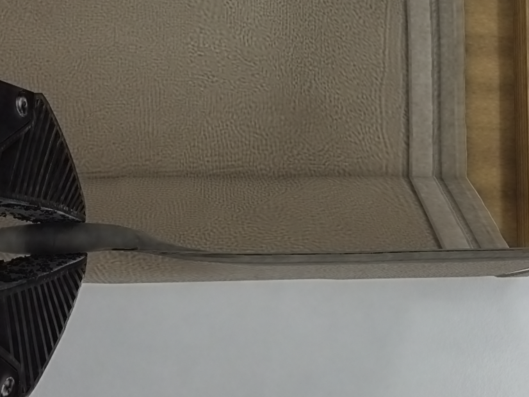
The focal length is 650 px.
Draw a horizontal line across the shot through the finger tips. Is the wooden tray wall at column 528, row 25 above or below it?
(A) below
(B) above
B
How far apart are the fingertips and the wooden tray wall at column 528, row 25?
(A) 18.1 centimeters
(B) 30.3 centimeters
B
